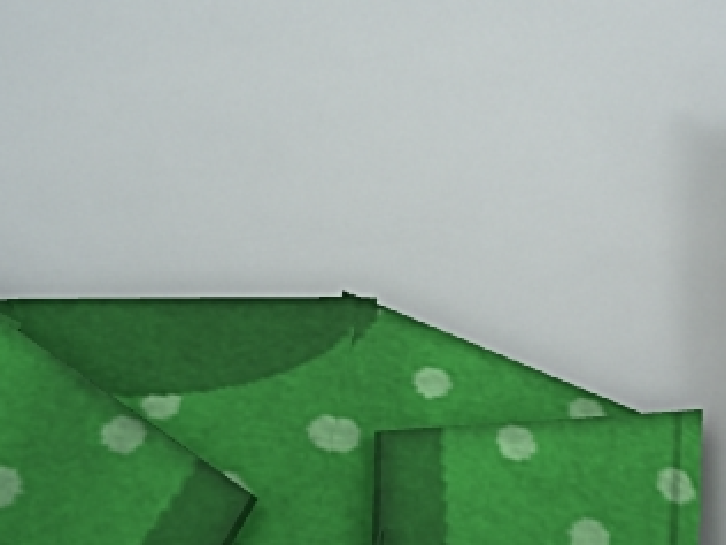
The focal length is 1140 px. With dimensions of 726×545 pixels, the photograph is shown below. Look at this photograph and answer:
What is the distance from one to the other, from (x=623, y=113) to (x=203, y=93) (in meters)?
0.12

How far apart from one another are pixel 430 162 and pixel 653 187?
0.06 metres

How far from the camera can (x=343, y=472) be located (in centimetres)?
24.0

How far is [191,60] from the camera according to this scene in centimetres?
32.4

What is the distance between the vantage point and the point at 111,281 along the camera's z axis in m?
0.27

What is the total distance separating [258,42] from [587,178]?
0.338 feet

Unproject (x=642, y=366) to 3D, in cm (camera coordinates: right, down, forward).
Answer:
(6.8, 2.3, 27.5)

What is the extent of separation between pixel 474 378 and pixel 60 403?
90 mm

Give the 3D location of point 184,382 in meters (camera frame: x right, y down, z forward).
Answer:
(-0.038, 0.024, 0.249)

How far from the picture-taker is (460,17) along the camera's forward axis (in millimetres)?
354

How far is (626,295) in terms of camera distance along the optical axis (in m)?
0.29

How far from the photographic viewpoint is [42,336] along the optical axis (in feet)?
0.83

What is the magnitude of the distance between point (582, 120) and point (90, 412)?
169mm

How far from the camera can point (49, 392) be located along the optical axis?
0.783 ft

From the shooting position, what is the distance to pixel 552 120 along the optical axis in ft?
1.08

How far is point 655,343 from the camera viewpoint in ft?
0.92

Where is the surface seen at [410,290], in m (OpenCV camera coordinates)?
(0.012, 0.004, 0.281)

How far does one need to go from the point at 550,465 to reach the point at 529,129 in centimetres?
11.7
